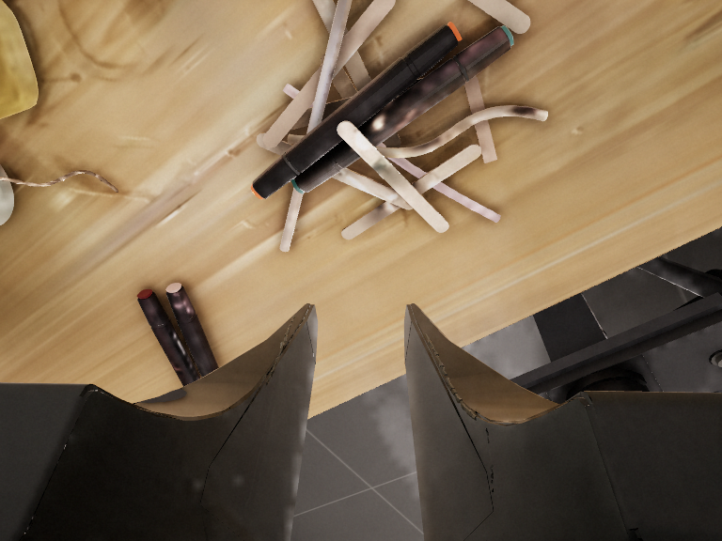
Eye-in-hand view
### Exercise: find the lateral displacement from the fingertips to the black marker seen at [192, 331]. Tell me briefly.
Estimate: 5.5 inches left.

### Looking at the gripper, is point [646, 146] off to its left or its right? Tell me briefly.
That's right.

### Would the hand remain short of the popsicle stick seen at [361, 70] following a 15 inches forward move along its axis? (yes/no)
No

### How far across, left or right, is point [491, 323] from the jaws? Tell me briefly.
Approximately 4.1 inches right.

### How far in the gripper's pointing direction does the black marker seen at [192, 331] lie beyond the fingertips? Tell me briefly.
4.6 inches from the fingertips.

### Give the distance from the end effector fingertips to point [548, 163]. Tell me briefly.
Something like 8.6 inches.

